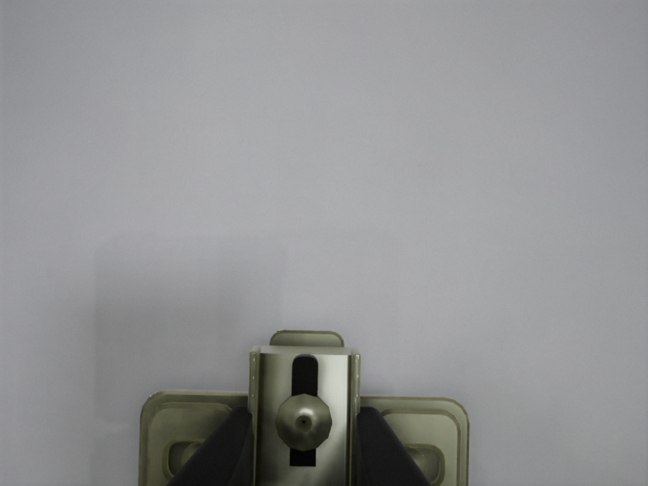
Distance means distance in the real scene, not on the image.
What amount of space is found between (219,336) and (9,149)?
0.065 meters

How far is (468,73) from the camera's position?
0.172 m

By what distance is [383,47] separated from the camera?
0.172 m

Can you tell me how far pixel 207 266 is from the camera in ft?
0.566

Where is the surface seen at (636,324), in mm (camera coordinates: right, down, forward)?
(72, 19, 173)

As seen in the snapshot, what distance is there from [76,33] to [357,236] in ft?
0.263

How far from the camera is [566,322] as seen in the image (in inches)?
6.81

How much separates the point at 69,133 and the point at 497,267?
0.104m

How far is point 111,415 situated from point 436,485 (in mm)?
86

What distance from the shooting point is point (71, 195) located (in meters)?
0.172

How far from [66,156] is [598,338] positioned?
5.13 inches

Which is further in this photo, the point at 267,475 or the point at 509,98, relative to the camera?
the point at 509,98

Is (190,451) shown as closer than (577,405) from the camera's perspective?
Yes

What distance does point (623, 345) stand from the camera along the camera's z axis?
6.81 inches

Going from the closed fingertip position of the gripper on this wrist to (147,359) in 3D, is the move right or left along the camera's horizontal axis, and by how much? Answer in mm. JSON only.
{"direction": "left", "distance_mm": 38}

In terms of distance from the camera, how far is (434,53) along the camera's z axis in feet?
0.564

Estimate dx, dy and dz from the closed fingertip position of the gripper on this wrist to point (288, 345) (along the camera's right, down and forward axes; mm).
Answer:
(-3, -13, 9)

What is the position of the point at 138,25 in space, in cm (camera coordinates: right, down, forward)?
(-4.3, -5.0, 17.2)

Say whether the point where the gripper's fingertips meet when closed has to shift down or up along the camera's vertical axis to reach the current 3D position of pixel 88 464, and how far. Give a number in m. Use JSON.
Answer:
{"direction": "down", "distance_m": 0.022}

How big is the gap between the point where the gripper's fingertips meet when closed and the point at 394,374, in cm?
6.4

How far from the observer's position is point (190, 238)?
0.566ft

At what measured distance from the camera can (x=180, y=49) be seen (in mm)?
172

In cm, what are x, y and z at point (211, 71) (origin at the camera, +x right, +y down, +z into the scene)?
(-2.6, -4.0, 17.2)

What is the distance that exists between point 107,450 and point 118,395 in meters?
0.013

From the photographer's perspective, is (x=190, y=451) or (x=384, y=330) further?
(x=384, y=330)
